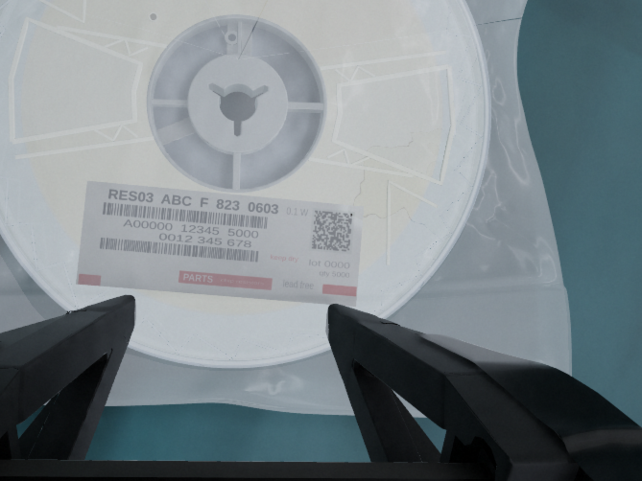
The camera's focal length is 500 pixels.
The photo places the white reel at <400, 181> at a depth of 6.9 inches.
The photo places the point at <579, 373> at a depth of 8.0 inches.
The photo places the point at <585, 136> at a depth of 7.9 inches.
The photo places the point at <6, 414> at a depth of 3.2 inches.
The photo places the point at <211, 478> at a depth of 3.2 inches.
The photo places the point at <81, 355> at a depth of 4.5 inches.
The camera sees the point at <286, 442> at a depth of 7.2 inches.
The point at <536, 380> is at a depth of 3.9 inches.
